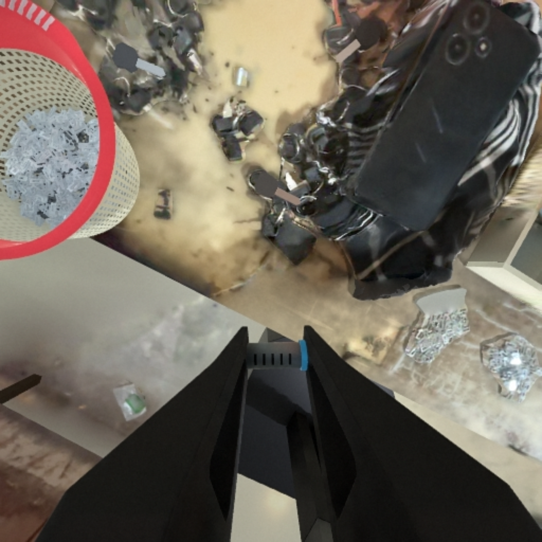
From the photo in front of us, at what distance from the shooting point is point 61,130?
7.30 inches

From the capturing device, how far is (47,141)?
184 millimetres

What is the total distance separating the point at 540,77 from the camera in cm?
17.2

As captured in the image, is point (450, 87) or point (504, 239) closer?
point (450, 87)

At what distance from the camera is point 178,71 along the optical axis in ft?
0.631

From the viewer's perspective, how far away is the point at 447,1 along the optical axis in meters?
0.164

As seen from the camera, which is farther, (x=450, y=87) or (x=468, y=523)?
(x=450, y=87)

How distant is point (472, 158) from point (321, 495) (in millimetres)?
789

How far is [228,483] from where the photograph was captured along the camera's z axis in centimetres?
7.0

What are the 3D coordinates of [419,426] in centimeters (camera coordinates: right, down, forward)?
(3.2, 3.3, 4.5)

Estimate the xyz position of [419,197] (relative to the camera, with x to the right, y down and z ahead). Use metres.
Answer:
(0.124, -0.062, 0.175)

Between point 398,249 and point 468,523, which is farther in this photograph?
point 398,249

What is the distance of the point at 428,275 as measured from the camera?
0.633 ft

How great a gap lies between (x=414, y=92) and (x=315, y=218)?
118 millimetres

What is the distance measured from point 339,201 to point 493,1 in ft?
0.671

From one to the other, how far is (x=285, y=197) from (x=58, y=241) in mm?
170

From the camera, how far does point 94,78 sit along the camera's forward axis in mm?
126
